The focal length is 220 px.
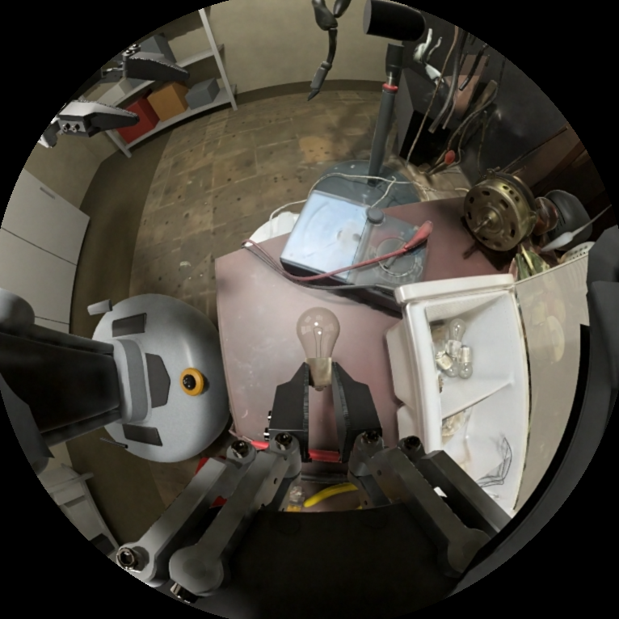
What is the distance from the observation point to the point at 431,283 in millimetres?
126

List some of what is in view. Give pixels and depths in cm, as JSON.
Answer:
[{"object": "motor", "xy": [486, 208], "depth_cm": 17.7}, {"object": "dark grey stand pole", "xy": [385, 115], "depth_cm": 42.0}, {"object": "glass light bulb", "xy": [320, 334], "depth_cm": 11.4}, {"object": "thick hanging cord", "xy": [440, 116], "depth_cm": 17.4}]

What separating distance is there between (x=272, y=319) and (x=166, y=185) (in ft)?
4.236

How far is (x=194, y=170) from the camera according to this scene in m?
0.948

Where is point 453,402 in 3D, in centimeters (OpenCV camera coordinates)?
(11.6, 7.5, 14.0)

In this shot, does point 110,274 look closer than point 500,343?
No

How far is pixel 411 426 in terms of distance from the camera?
0.505 ft

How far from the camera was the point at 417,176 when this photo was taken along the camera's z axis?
33.57 inches

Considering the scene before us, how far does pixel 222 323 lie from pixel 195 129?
1717 mm

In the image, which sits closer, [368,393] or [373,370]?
[368,393]

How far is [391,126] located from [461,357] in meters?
1.427

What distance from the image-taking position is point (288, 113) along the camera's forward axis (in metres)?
1.011

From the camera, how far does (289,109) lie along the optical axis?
1023 millimetres

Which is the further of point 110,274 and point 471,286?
point 110,274

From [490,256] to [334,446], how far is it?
31.1cm

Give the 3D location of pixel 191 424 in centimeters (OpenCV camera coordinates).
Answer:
(-30.3, 29.7, 45.9)

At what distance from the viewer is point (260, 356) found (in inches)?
8.60

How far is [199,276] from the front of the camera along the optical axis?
2.652ft
